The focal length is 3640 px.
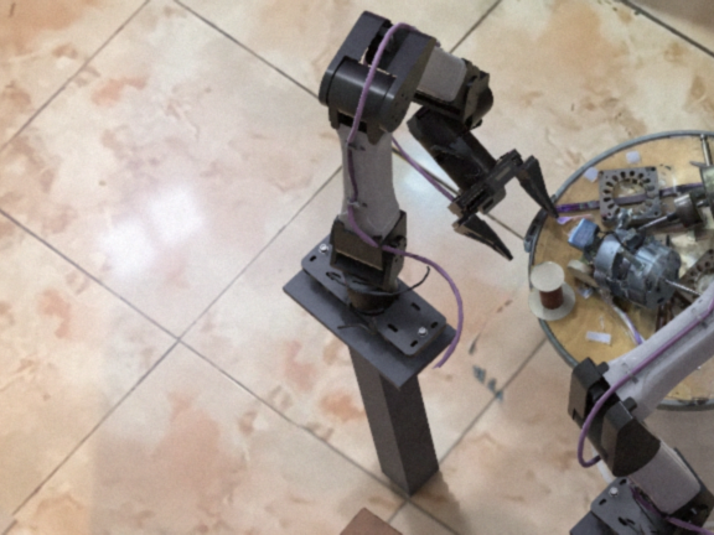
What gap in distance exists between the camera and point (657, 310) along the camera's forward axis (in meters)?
4.48

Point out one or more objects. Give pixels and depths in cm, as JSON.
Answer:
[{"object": "motor rotor", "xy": [687, 211], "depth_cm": 450.5}, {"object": "grey motor", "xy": [642, 275], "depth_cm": 441.7}, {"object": "copper wire spool", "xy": [550, 295], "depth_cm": 447.7}, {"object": "square stator plate", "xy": [608, 218], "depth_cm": 454.1}]

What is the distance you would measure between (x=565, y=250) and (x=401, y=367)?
0.842 ft

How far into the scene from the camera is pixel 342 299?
177.83 inches

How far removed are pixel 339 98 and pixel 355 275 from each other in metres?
0.32

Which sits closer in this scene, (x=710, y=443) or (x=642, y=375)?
(x=642, y=375)

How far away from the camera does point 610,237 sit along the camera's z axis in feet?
14.63

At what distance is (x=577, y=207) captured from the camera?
4.57 meters

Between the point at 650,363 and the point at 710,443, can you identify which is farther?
the point at 710,443

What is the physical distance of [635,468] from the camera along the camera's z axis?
13.084 feet

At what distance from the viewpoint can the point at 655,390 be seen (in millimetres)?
3905

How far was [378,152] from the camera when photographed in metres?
4.27

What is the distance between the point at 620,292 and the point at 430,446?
49.1 cm

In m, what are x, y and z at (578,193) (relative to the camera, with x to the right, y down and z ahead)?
(0.279, -0.093, 4.584)

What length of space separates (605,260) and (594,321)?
0.289 ft

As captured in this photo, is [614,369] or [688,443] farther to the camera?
[688,443]

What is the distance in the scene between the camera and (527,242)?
14.949ft

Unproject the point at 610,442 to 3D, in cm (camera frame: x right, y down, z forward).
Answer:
(27.3, 18.9, 392.5)
